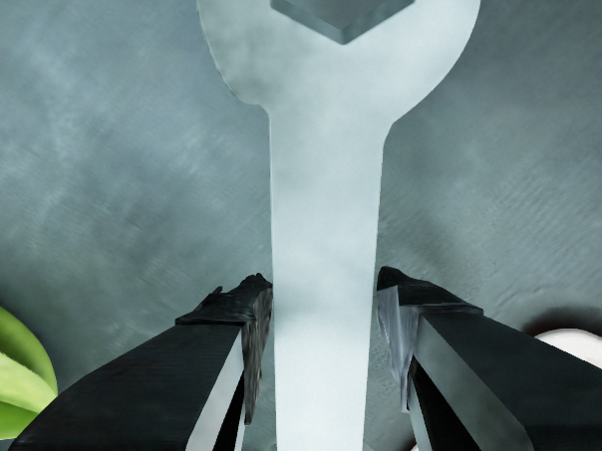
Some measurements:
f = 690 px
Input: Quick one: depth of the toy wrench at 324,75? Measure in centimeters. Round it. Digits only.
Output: 12
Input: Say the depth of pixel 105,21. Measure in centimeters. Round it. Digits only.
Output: 18
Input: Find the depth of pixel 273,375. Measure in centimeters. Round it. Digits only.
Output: 25
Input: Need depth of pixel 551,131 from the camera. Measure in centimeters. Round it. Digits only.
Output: 20
